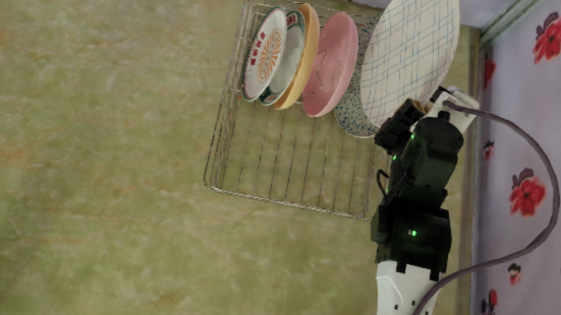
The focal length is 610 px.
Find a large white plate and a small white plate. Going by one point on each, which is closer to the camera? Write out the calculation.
Large white plate: pixel (391, 67), depth ≈ 99.0 cm
Small white plate: pixel (255, 81), depth ≈ 113.6 cm
Compare the depths: 99.0 < 113.6
Answer: large white plate
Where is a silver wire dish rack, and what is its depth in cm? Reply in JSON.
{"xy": [255, 198], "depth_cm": 101.4}
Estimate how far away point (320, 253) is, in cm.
111.5
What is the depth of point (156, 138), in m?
1.137
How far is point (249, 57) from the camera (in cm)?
118.0
